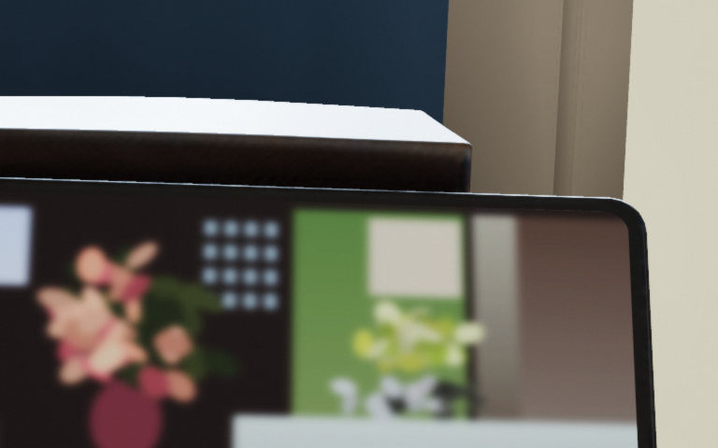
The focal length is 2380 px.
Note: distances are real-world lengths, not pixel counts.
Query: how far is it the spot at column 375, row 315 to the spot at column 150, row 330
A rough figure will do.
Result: 5 cm.
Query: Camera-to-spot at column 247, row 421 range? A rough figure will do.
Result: 49 cm.
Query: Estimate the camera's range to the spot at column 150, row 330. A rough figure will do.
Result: 49 cm.
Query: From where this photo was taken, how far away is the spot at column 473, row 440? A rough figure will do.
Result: 49 cm.
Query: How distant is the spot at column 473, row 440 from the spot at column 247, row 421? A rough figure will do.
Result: 5 cm.
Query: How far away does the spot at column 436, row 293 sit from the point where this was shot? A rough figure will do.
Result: 50 cm.
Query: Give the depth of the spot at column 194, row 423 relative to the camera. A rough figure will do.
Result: 49 cm.
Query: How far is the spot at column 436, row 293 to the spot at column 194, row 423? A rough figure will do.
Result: 6 cm.
